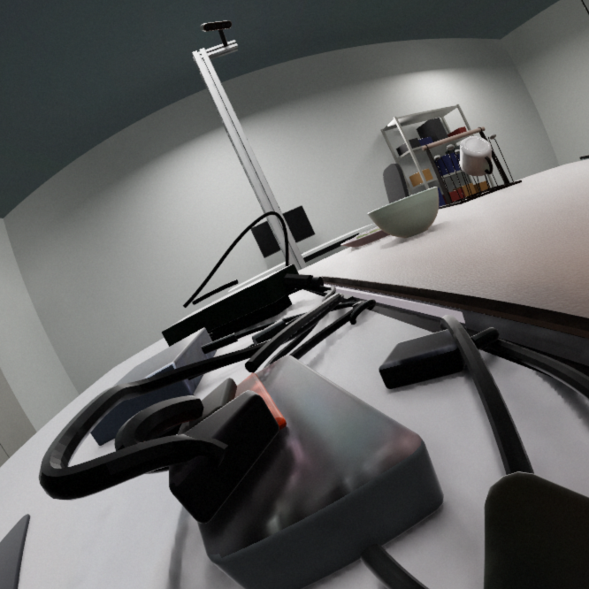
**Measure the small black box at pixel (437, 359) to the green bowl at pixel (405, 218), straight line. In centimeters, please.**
39

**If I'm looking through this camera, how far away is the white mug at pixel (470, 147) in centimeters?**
72

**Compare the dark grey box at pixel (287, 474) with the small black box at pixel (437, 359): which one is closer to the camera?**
dark grey box

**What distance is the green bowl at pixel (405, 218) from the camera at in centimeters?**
46

